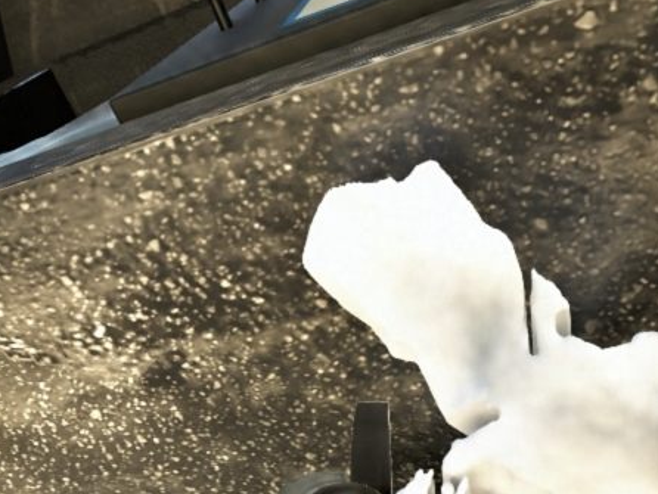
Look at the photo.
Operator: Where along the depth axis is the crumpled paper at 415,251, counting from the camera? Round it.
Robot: About 8 inches.
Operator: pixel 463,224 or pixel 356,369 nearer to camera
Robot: Pixel 463,224.
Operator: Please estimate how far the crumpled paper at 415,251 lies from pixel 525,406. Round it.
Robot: About 2 inches.
